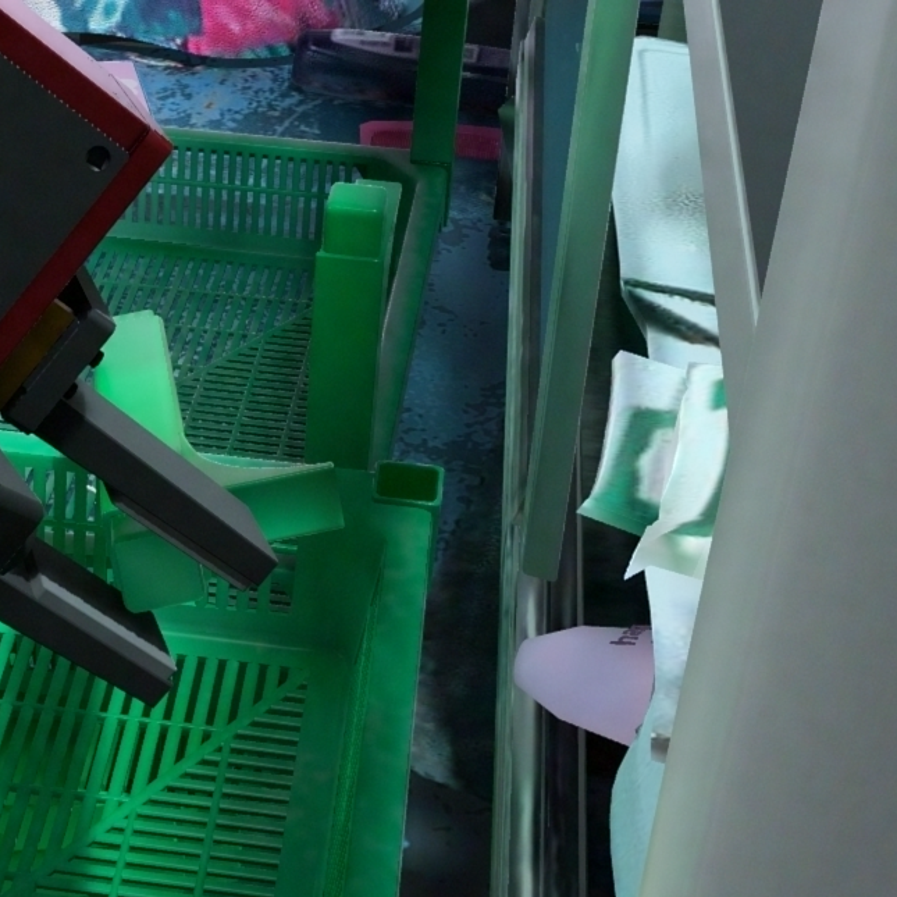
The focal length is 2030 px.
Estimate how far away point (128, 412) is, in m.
0.507
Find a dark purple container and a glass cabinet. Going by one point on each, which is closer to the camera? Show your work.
Dark purple container: at (390, 71), depth ≈ 120.5 cm
Glass cabinet: at (565, 262), depth ≈ 59.4 cm
Comparison: 59.4 < 120.5
Closer to the camera: glass cabinet
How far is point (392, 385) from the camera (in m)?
0.868
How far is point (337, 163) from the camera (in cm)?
104.4
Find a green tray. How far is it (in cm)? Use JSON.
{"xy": [420, 230], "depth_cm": 97.6}
